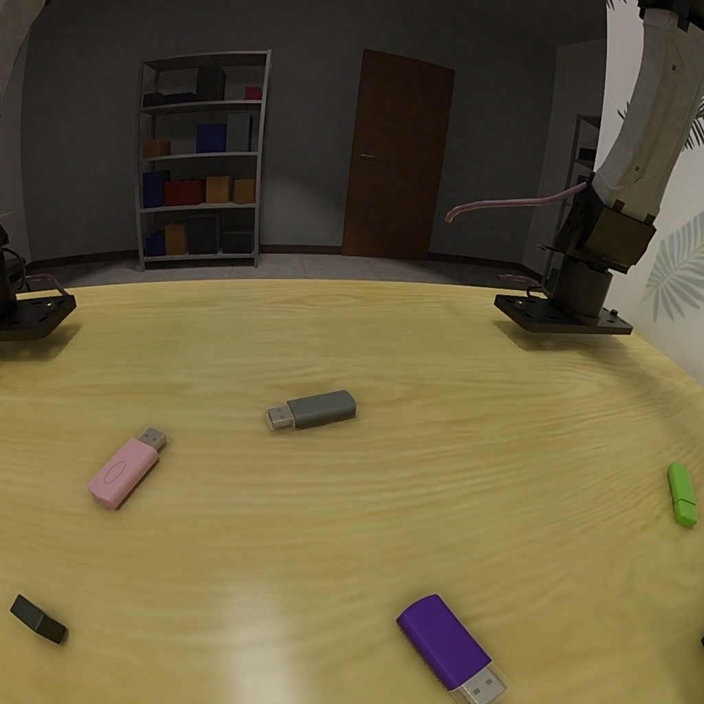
Query: What's nearer the camera in this picture, the purple usb drive seen at (423, 628) or the clear usb drive cap seen at (156, 441)?
Result: The purple usb drive.
Query: Say how far the gray usb drive seen at (307, 412) is from the purple usb drive seen at (423, 628). Report lengths in cm. No need to be exact.
Result: 13cm.
Query: which of the pink usb drive seen at (122, 471) and the gray usb drive seen at (307, 412) does the camera see from farther away
Result: The gray usb drive.
Query: How far into the scene is the green usb drive seen at (679, 487), counting from the camera in cm? No need to be exact.
Result: 15cm.
Query: Compare the depth of the surface at (123, 577) and the surface at (655, 113). Which is farther?
Result: The surface at (655, 113).
Query: From this vantage point, how far off is the surface at (600, 346) in cm? No need to be exact.
Result: 35cm.
Query: In this picture, how far from the camera is the surface at (224, 537) in cm? No need to be exact.
Result: 13cm.
Query: The surface at (168, 337) and the surface at (194, 612): which one is nearer to the camera?
Result: The surface at (194, 612).
